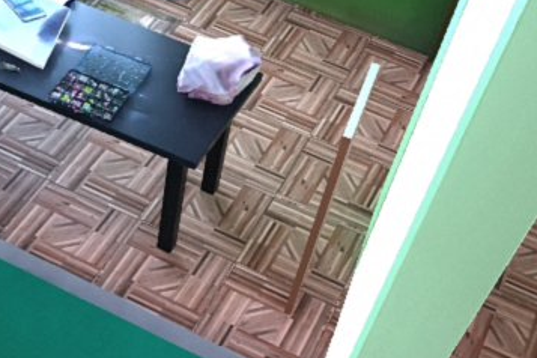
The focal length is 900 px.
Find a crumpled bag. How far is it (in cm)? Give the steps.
Position in the image: (221, 75)
Endpoints: (188, 55), (251, 81)
Span in the image = √((251 - 188)² + (81 - 55)²) = 68 px
Real span ≈ 17.8 cm
Distance from the camera = focal length · real span / span in the image = 900 · 17.8 / 68 = 235.6 cm
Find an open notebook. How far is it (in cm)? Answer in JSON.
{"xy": [26, 38], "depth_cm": 238.4}
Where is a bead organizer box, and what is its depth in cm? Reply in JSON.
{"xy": [95, 72], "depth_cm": 238.1}
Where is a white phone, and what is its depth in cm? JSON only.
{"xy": [20, 5], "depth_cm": 245.2}
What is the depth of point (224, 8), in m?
3.34
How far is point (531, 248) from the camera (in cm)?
277.4
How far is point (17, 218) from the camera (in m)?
2.61
